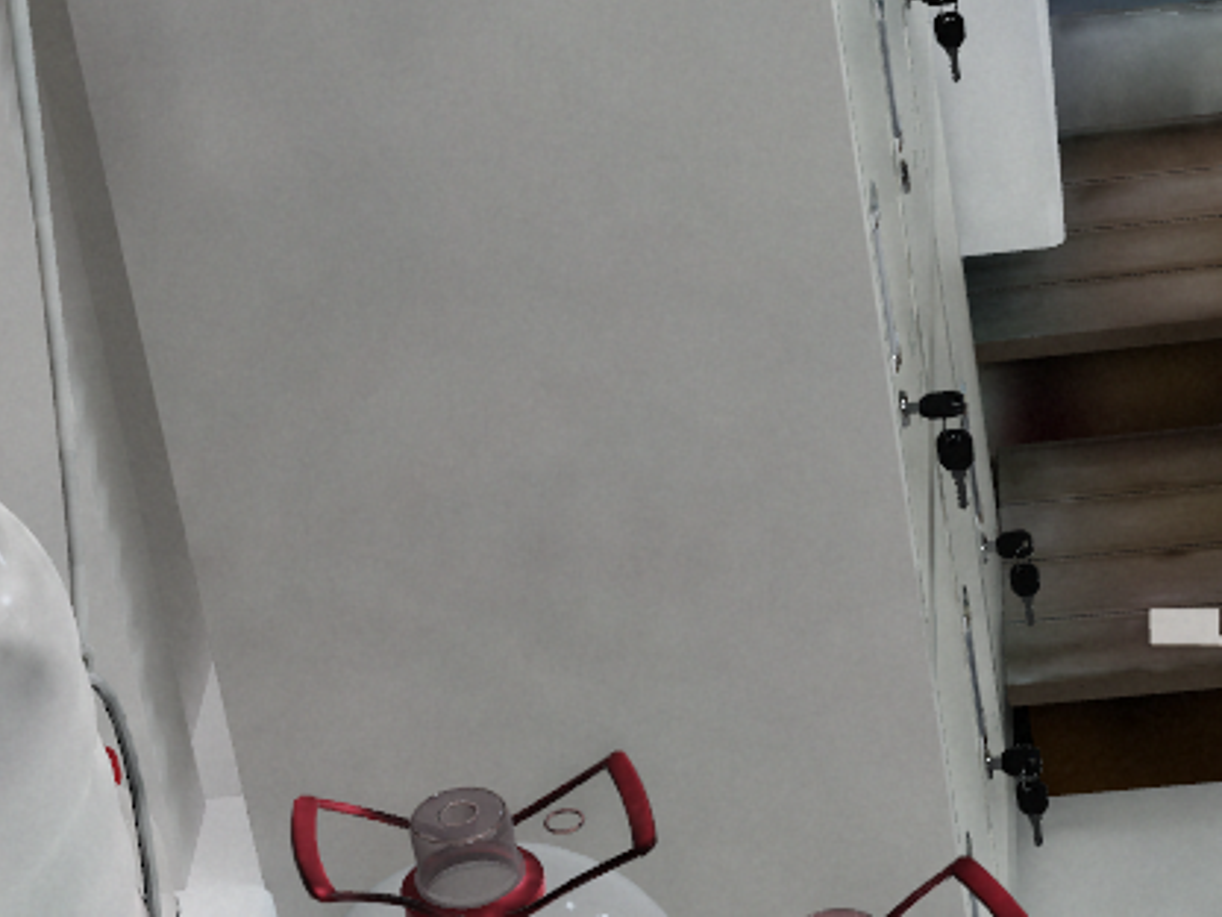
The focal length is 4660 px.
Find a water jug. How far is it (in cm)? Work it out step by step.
Pixel: (477, 850)
Edge pixels: (290, 833), (657, 833)
Size in pixels = 657 - 290 = 367 px
Real size ~ 21.0 cm
Distance = focal length * real size / size in pixels = 4660 * 21.0 / 367 = 266.6 cm
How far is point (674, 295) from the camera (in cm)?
263.9
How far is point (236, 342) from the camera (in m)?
2.688
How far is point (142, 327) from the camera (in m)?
2.691
